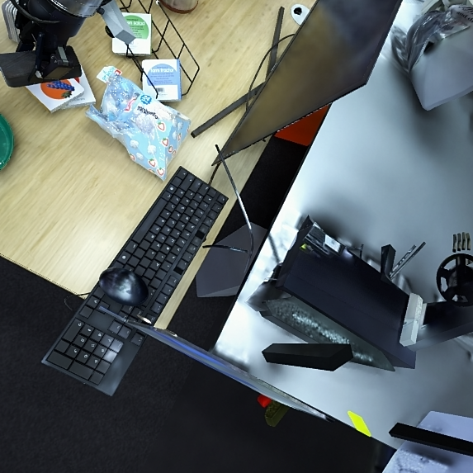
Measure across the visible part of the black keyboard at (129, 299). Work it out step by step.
True span ≈ 43.4 cm
Opposite edges: (76, 379), (207, 183)
Span in pixels = √((207 − 76)² + (379 − 183)²) = 236 px
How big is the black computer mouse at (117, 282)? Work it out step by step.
True span ≈ 9.4 cm
Opposite edges: (100, 274), (147, 298)
Span in pixels = √((147 − 100)² + (298 − 274)²) = 53 px
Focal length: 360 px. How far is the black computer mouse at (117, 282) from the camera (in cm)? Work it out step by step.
Distance = focal length × true span / span in pixels = 360 × 9.4 / 53 = 63.8 cm
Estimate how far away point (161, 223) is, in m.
0.729
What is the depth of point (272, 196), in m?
1.847
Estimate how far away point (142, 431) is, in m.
1.311
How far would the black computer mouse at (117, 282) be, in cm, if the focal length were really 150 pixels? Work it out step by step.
Distance = focal length × true span / span in pixels = 150 × 9.4 / 53 = 26.6 cm
